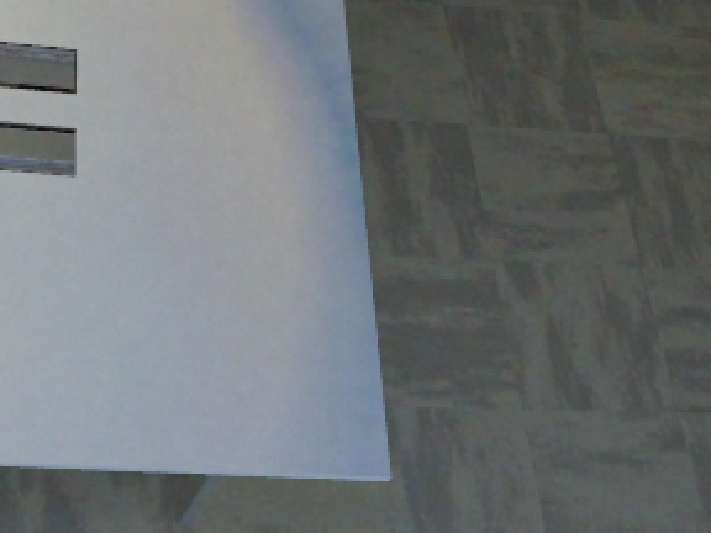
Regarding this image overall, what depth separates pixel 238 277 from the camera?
97.12 inches

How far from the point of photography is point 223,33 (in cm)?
275.1

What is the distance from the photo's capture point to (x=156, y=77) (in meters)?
2.640

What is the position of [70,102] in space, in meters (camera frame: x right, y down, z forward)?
(-0.575, -0.334, 2.543)

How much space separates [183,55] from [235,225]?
1.380 feet

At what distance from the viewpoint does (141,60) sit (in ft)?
8.693

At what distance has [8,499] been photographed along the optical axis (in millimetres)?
3157

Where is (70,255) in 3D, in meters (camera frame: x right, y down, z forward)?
(-0.539, -0.022, 2.375)

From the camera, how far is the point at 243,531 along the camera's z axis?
10.889ft

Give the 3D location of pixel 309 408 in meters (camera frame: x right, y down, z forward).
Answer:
(-0.085, 0.265, 2.378)

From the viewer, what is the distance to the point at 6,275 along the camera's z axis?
2313 mm

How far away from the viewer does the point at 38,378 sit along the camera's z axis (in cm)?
223.4

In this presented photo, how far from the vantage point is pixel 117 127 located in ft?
8.365
